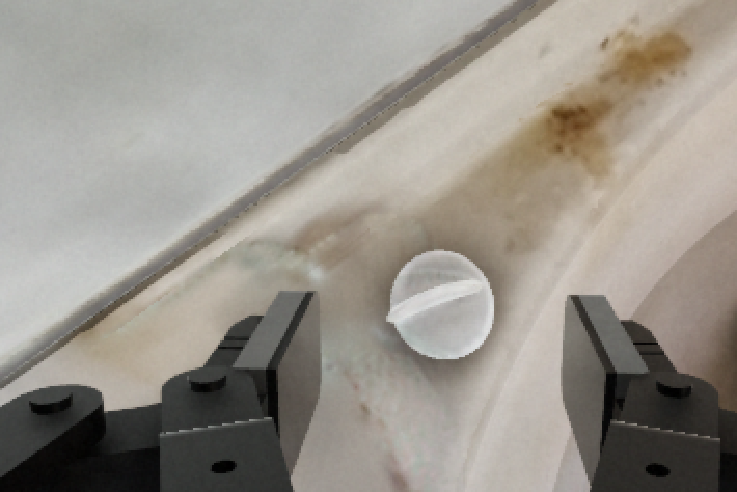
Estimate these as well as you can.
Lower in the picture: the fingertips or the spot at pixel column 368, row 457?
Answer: The spot at pixel column 368, row 457.
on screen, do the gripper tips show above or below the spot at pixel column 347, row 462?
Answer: Above.
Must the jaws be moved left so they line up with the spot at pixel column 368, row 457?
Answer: Yep.
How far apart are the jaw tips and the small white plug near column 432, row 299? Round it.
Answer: Approximately 3 cm.
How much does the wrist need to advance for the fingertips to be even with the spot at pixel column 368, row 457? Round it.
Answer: Approximately 3 cm.
